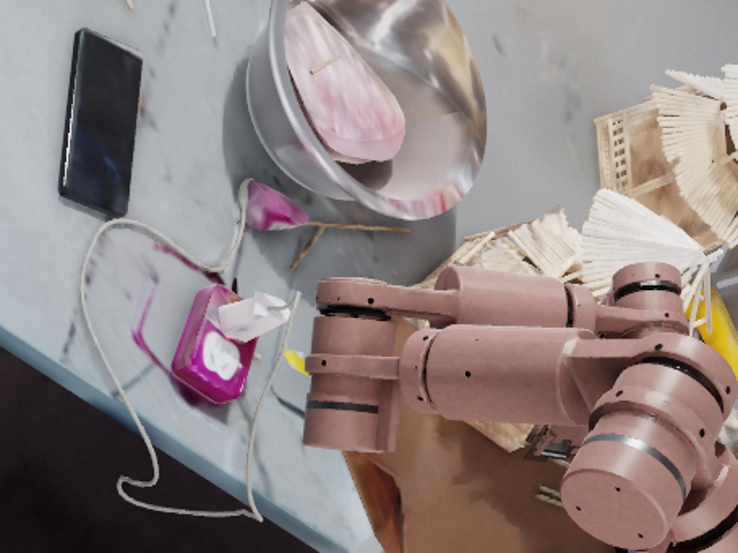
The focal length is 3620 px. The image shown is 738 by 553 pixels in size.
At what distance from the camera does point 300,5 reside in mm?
3324

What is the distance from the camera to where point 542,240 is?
3373mm

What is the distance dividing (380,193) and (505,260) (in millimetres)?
132

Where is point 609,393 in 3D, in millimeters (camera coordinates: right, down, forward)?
(173, 84, 2609)

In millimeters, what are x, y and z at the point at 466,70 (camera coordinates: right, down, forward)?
(91, -193, 3395)

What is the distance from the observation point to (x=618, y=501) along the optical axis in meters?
2.566

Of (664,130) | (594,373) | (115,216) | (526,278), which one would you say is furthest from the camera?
(664,130)

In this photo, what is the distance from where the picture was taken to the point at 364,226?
3371mm

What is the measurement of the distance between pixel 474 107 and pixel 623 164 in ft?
0.988

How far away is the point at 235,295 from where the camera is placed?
10.476 ft

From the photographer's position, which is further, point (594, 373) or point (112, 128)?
point (112, 128)

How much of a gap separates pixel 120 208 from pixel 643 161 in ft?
2.387

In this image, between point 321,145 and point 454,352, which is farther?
point 321,145

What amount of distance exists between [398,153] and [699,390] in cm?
85.0

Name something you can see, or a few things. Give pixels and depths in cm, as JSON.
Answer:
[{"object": "white charging cable", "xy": [297, 360], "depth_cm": 311.5}, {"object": "stainless steel bowl", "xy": [404, 23], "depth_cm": 340.0}, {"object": "black phone", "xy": [104, 62], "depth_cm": 319.5}]

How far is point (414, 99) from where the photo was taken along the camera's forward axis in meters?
3.414

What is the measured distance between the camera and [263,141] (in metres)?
3.303

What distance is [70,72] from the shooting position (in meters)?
3.175
